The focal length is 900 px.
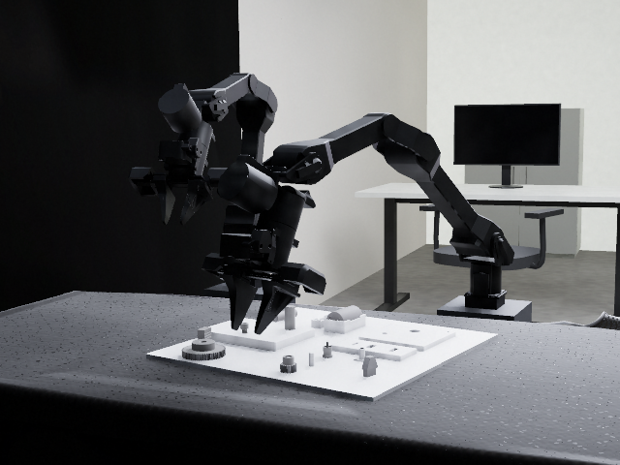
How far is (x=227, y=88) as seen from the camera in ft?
5.56

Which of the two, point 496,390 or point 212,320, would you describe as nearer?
point 496,390

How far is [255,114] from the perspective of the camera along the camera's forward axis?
72.98 inches

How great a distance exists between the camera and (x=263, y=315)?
1.22 metres

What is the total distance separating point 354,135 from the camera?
1346mm

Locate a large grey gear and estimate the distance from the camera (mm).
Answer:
(197,350), 1278 mm

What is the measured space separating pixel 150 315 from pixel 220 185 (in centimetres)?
45.3

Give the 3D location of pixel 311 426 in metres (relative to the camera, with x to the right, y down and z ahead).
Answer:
(0.002, 0.217, 1.004)

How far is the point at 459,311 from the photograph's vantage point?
1.61 meters

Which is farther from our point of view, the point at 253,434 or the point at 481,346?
the point at 481,346

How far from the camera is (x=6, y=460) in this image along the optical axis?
1.18 m

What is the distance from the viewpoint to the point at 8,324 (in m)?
1.54

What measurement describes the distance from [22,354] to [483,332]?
70.7 cm

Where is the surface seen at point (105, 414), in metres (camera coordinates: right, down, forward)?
(-0.252, 0.224, 1.103)

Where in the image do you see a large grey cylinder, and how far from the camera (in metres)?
[356, 312], 1.451 metres

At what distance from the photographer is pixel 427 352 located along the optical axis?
1.30 metres

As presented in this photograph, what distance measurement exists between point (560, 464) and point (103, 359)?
0.69 m

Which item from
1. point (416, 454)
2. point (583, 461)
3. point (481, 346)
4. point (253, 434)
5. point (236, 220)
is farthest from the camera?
point (236, 220)

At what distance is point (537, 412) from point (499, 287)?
604 millimetres
